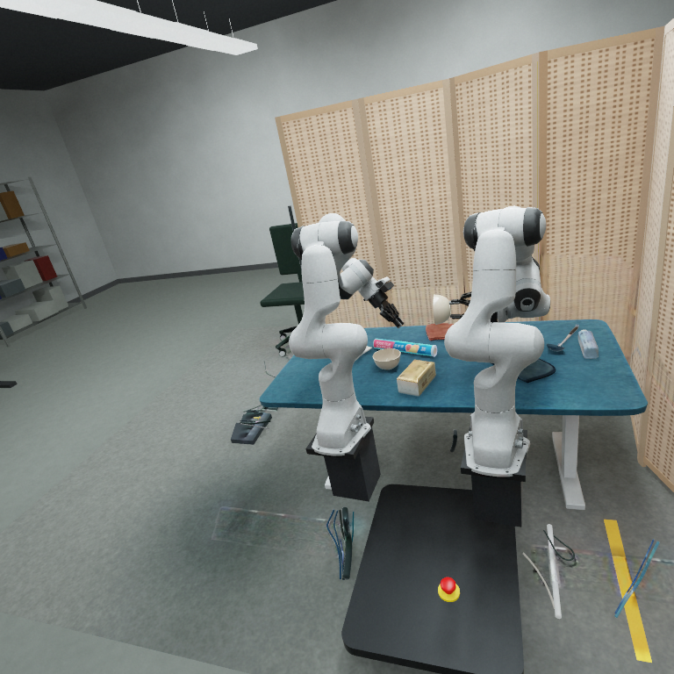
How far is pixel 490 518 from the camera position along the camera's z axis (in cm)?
140.6

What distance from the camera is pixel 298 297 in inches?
135.98

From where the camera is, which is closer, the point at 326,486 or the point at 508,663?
the point at 508,663

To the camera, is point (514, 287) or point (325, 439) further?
point (325, 439)

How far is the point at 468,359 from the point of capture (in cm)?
122.6

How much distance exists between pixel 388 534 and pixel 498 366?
2.885 ft

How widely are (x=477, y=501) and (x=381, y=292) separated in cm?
87.6

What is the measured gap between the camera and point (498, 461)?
4.032ft

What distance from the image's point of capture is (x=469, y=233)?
4.138 feet

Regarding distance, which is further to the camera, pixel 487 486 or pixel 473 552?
pixel 473 552

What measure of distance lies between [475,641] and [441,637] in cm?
9.5

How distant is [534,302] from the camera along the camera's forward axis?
5.043ft

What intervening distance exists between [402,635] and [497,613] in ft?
0.976

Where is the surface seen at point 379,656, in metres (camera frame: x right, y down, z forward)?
(0.126, 0.947, 1.327)

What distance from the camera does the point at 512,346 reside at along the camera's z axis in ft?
3.763

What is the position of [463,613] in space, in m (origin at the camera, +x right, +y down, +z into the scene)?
(0.394, 0.857, 1.387)

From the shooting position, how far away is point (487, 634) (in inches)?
51.93
